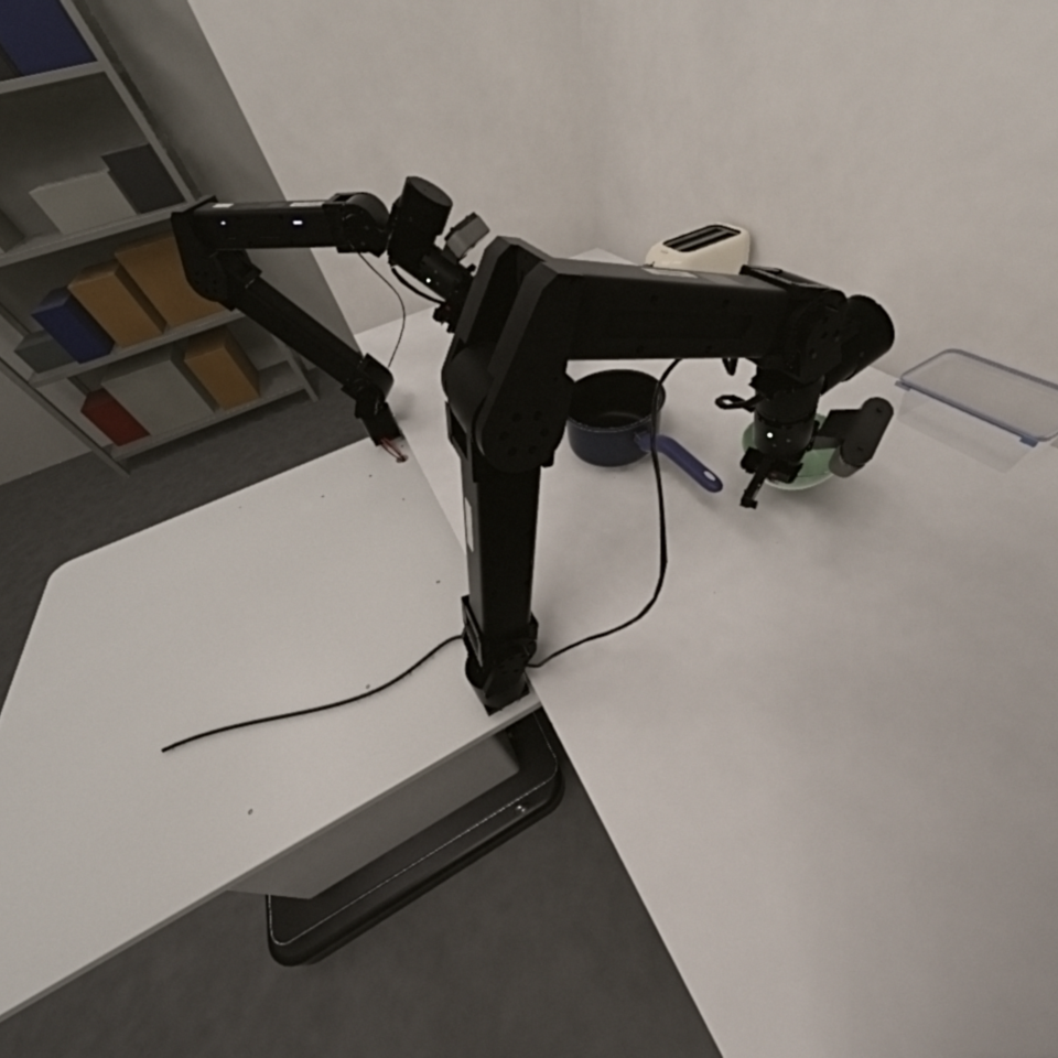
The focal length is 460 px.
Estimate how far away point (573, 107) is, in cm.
113.8
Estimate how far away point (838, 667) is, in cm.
47.8
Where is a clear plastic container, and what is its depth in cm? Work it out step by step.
Pixel: (960, 397)
Opposite edges: (973, 459), (1007, 366)
Size in pixels = √((1007 − 973)² + (459 − 366)²) = 99 px
True size ≈ 13.4 cm
Depth = focal length × true size / size in pixels = 460 × 13.4 / 99 = 62.3 cm
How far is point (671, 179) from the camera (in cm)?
101.2
